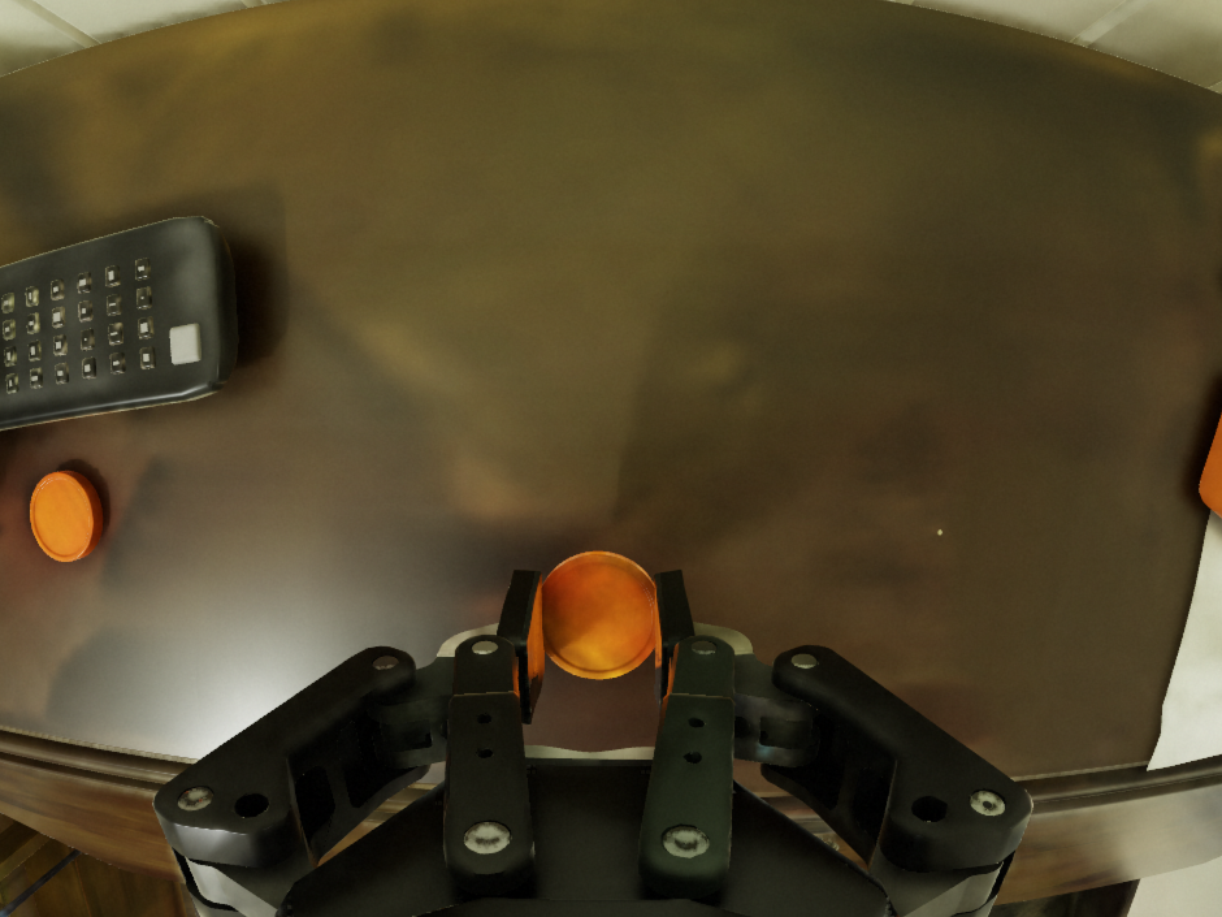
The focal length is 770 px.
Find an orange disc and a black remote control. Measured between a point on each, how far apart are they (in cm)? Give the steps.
Orange disc: pixel (609, 610), depth ~ 18.9 cm
Black remote control: pixel (126, 301), depth ~ 19.3 cm
Difference in the image plane ~ 17.0 cm
Depth difference = 19.3 - 18.9 = 0.4 cm
Distance = sqrt(difference in the image plane**2 + depth difference**2) = sqrt(17.0**2 + 0.4**2) = 17.0 cm
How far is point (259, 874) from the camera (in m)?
0.098
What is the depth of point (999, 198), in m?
0.210
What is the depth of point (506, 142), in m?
0.209
